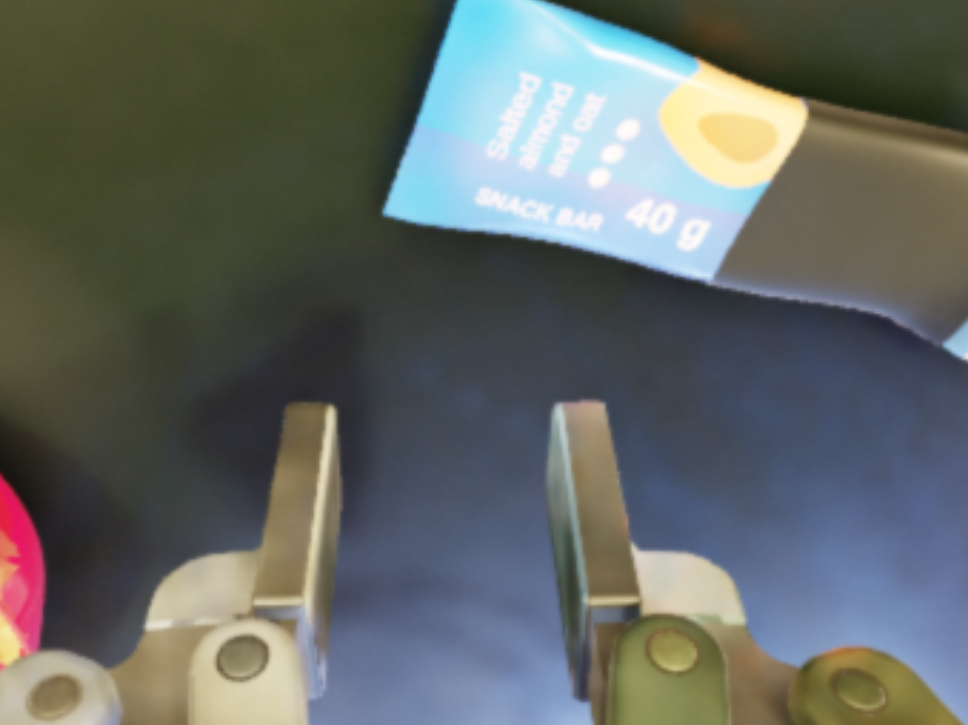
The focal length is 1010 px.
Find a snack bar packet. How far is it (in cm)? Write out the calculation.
Pixel: (892, 226)
Endpoints: (739, 290), (800, 97)
Apparent size = sqrt((800 - 739)**2 + (290 - 97)**2) = 202 px
Actual size ~ 4.1 cm
Distance = focal length * actual size / apparent size = 1010 * 4.1 / 202 = 20.5 cm
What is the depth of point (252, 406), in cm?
25.1
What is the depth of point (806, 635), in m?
0.319
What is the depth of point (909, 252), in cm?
20.6
